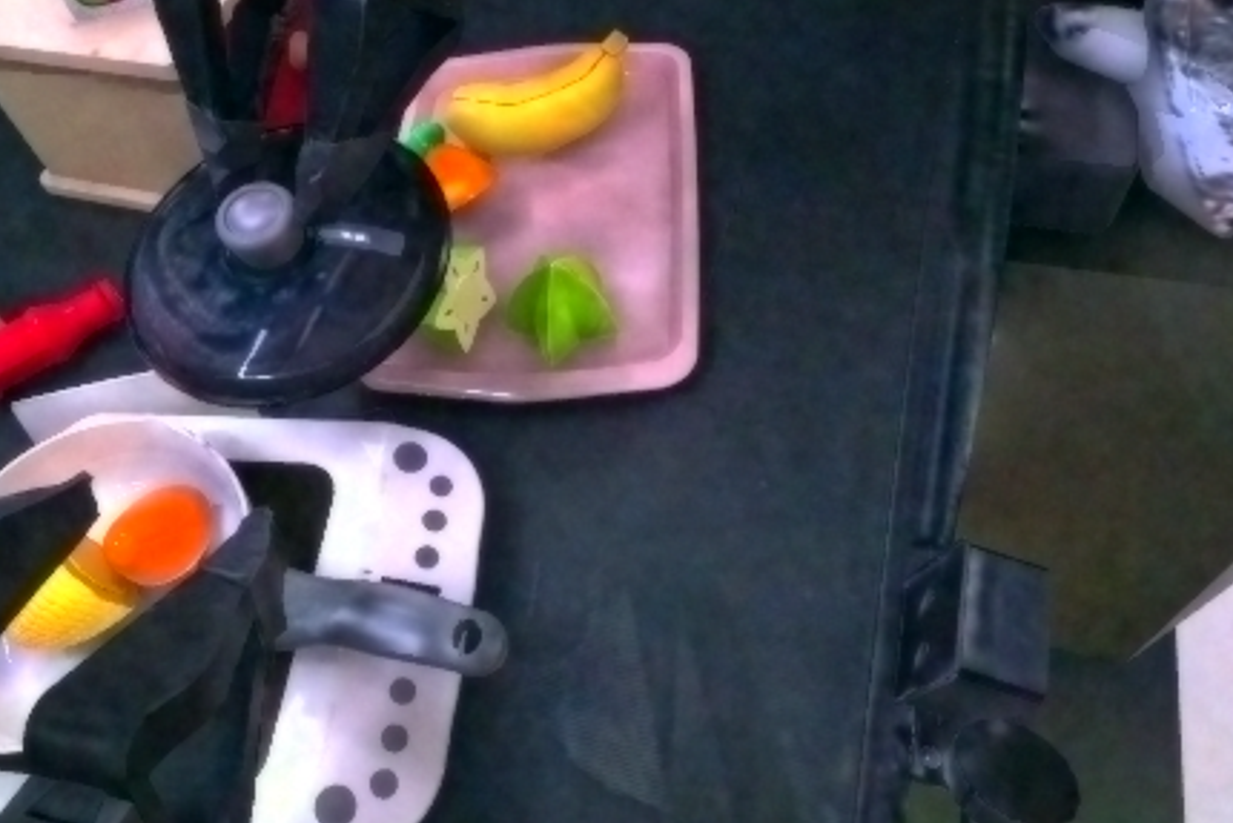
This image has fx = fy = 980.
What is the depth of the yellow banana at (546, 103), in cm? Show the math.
Actual size ≈ 8.6 cm
Endpoints: (456, 136), (624, 76)
Size in pixels = √((624 - 456)² + (136 - 76)²) = 178 px
Depth = focal length × actual size / size in pixels = 980 × 8.6 / 178 = 47.3 cm
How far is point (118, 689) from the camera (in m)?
0.16
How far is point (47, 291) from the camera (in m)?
0.51
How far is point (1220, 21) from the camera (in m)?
0.55
